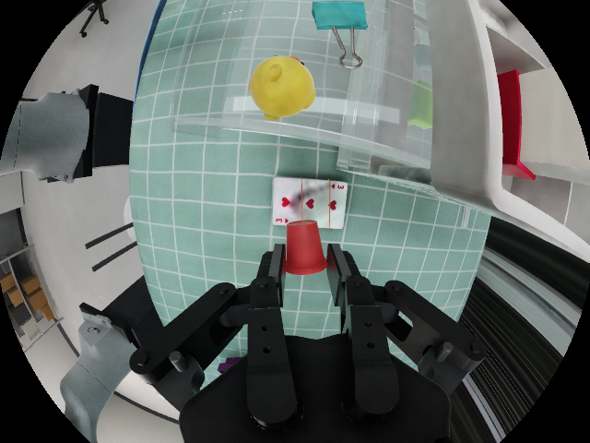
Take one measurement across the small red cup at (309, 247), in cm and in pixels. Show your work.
True size ≈ 2.3 cm
Opposite edges: (286, 247), (322, 247)
Size in the image = 322 − 286 = 36 px
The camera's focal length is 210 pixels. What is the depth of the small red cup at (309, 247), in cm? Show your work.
Distance = focal length × true size / size in the image = 210 × 2.3 / 36 = 13.4 cm
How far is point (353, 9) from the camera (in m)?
0.07
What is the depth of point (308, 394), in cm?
4.5
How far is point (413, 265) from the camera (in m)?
0.27
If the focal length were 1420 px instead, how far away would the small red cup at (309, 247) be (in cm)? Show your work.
Distance = focal length × true size / size in the image = 1420 × 2.3 / 36 = 90.7 cm
